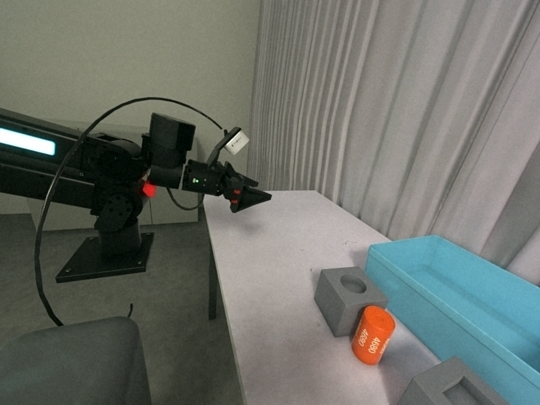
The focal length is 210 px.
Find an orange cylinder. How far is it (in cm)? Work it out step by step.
Location: (365, 342)
Edge pixels: (359, 360), (384, 310)
Apparent size = √((384 - 359)² + (360 - 310)²) = 56 px
Actual size ≈ 9.2 cm
Distance from the camera = focal length · actual size / apparent size = 210 · 9.2 / 56 = 34.5 cm
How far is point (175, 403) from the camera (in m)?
0.857
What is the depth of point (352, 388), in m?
0.316
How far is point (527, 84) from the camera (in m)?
0.447
